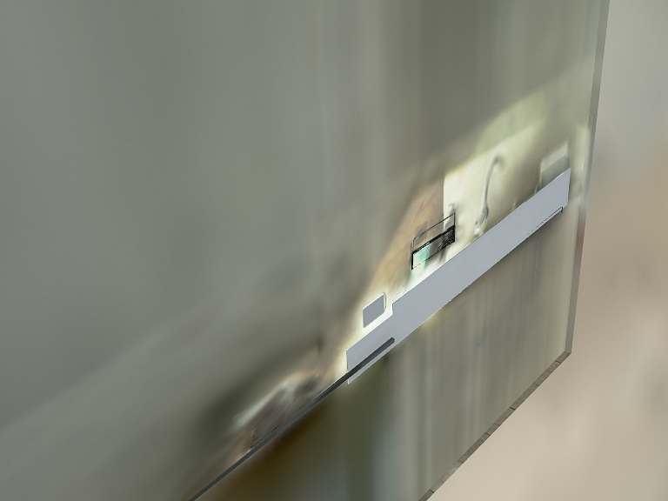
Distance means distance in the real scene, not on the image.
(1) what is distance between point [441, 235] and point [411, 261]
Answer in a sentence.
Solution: Going straight from point [441, 235] to point [411, 261] covers 0.17 meters.
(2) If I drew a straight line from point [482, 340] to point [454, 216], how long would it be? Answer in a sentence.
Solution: Point [482, 340] and point [454, 216] sit about 0.72 meters from each other.
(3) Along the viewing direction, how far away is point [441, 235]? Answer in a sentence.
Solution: In camera coordinates, point [441, 235] has a depth of 3.18 meters.
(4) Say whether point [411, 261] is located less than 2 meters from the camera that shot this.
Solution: nope
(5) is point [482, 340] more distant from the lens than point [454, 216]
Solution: yep
